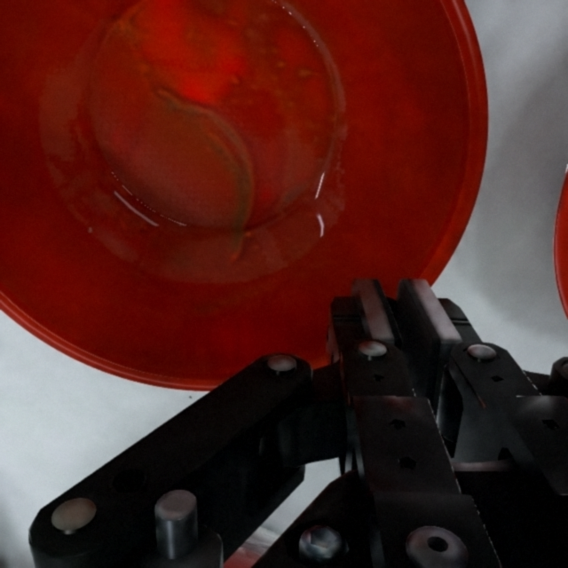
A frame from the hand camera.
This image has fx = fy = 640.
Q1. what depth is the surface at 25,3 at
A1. ~186 mm

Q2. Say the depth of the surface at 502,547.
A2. ~83 mm

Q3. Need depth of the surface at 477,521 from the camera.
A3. ~75 mm

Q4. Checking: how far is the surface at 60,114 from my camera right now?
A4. ~217 mm

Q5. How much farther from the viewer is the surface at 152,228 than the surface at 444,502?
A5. ~163 mm

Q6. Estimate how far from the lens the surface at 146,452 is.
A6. ~96 mm

